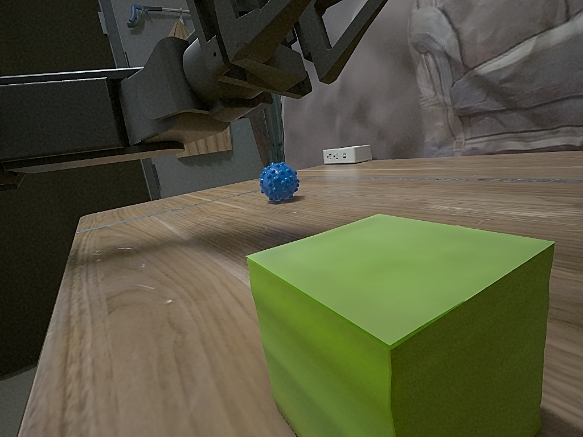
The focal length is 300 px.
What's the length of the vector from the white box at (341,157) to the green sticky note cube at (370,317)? Approximately 86.3 centimetres
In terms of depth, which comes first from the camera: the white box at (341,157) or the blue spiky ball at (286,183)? The blue spiky ball
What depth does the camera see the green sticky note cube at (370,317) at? Approximately 4.9 centimetres
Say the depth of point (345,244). Approximately 8.5 centimetres
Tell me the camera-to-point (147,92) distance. Approximately 23.9 centimetres
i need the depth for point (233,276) Approximately 20.8 centimetres
